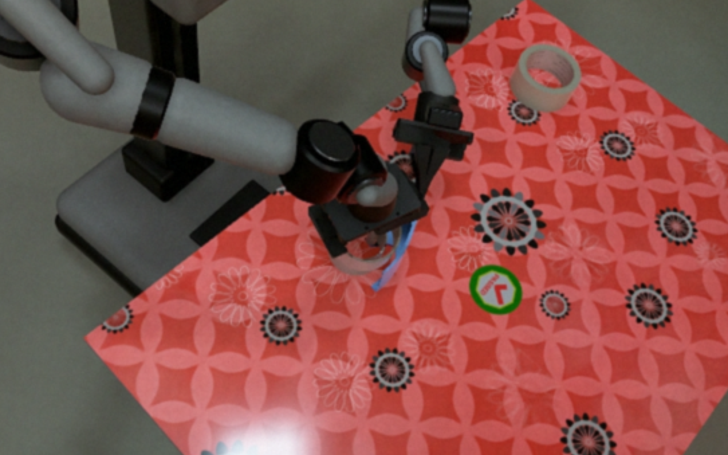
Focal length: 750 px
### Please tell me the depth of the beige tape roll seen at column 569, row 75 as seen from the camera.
The beige tape roll seen at column 569, row 75 sits about 1.21 m away.

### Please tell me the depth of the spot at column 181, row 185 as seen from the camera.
The spot at column 181, row 185 sits about 1.64 m away.

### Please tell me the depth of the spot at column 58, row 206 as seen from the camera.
The spot at column 58, row 206 sits about 1.61 m away.

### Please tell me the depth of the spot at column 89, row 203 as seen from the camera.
The spot at column 89, row 203 sits about 1.60 m away.

